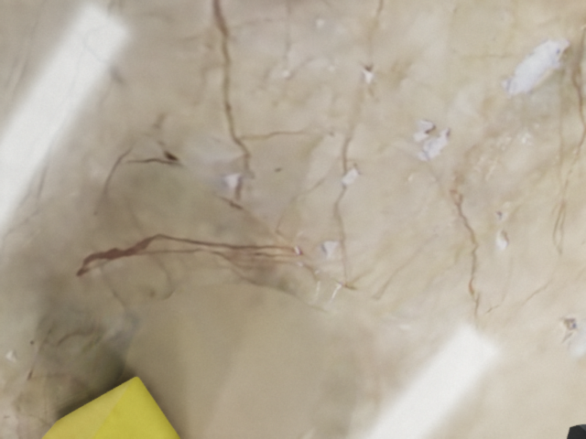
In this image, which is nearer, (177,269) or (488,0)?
(488,0)

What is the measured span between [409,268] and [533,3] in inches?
5.28

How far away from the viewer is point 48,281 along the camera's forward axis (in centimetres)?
29.5

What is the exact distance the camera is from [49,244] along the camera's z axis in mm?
291

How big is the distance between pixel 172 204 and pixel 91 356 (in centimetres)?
9.2

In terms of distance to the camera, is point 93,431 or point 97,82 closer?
point 93,431

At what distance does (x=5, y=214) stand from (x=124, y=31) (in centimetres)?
10.9

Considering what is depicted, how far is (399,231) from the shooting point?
28.3 cm

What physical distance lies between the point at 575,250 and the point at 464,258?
5.3cm

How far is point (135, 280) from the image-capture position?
293mm

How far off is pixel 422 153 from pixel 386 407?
0.432ft

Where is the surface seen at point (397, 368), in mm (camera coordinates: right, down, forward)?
(53, 76, 296)

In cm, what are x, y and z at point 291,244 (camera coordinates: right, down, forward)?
(-0.1, 1.2, 28.6)

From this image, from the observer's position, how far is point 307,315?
29.3 cm

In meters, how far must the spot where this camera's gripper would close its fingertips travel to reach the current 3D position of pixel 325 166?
0.202

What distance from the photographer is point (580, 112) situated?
269mm

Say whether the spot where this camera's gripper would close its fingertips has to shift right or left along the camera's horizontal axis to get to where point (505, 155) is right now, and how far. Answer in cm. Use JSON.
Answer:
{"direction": "right", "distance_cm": 9.7}

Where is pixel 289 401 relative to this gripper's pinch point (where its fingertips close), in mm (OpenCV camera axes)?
(-5, 55, 214)

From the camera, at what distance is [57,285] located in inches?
11.62

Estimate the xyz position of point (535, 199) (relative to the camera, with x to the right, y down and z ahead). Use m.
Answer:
(0.116, -0.009, 0.277)

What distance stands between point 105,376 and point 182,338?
0.046 m

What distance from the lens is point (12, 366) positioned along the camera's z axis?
0.304 m

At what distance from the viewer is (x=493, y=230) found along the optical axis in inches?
11.06

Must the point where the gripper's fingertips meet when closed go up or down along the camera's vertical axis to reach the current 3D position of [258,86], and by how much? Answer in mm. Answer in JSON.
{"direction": "up", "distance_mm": 102}

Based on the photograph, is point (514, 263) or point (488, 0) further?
point (514, 263)
